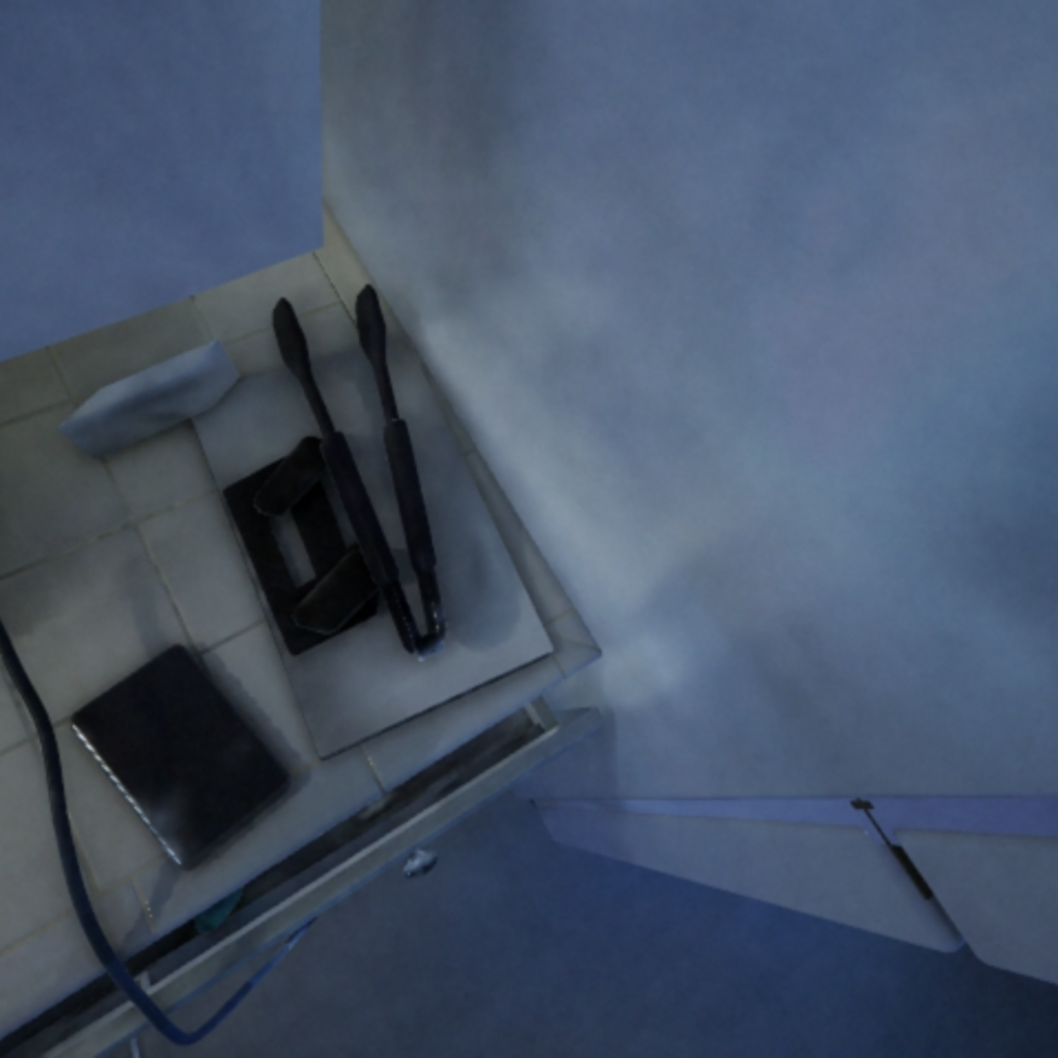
### Need the thin rectangular slab at (135, 726)'s length.
(A) 8 cm (B) 5 cm (C) 3 cm (D) 13 cm
(D) 13 cm

### How far into the scene is the thin rectangular slab at (135, 726), counting from the camera?
(A) 18 cm (B) 47 cm (C) 29 cm
(B) 47 cm

